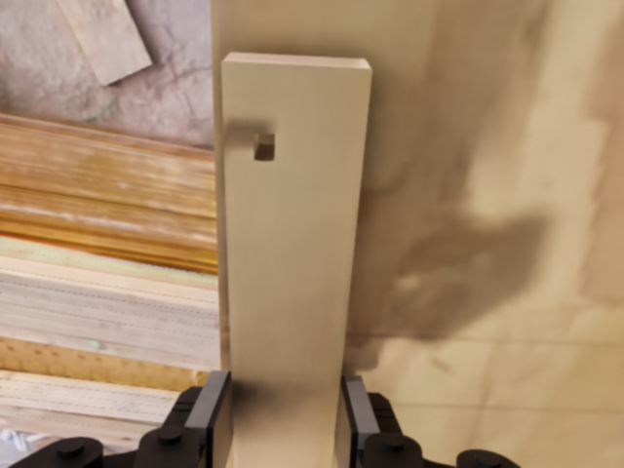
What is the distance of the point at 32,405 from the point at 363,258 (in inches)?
52.93

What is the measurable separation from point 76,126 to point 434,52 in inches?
38.51

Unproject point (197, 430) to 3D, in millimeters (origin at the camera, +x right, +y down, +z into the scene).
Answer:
(-26, 44, 113)

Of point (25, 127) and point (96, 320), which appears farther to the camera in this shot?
point (96, 320)

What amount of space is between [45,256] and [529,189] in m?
1.008

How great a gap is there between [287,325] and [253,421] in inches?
1.46

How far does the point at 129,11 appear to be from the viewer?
0.860 metres

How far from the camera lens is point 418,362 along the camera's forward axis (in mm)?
167

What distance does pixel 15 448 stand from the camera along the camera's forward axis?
4.545ft

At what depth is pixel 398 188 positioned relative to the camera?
5.33 inches

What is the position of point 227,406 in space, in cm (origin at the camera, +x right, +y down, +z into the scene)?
(-2.2, 4.6, 13.5)

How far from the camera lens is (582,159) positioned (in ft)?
0.434

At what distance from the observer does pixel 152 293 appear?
3.253 ft

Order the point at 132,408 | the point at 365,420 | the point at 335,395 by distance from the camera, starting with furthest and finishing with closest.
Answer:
the point at 132,408 → the point at 335,395 → the point at 365,420

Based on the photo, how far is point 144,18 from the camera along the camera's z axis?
869 mm

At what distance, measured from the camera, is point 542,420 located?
0.183 meters

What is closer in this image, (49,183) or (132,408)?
(49,183)
